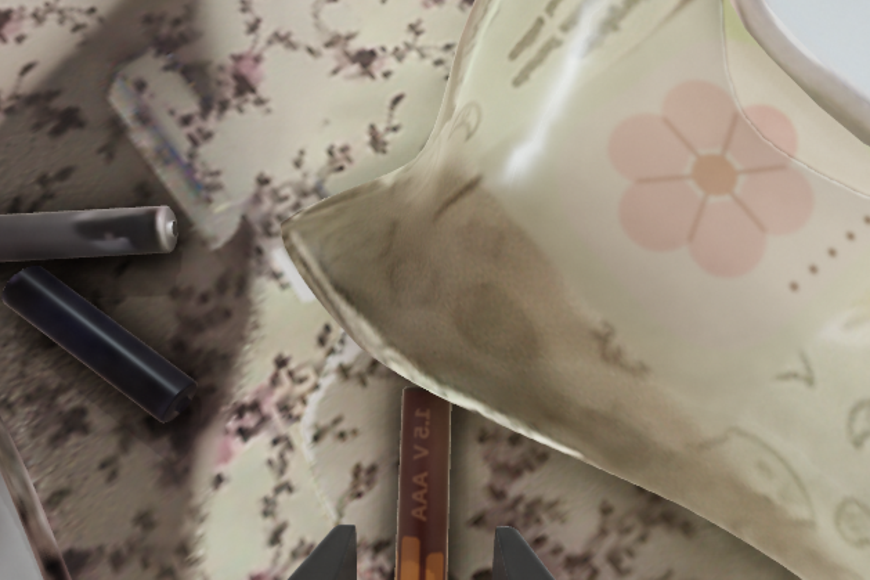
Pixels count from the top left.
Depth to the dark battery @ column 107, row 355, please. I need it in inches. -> 5.5
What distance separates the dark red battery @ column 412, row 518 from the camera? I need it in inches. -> 5.3
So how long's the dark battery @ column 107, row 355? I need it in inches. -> 1.8
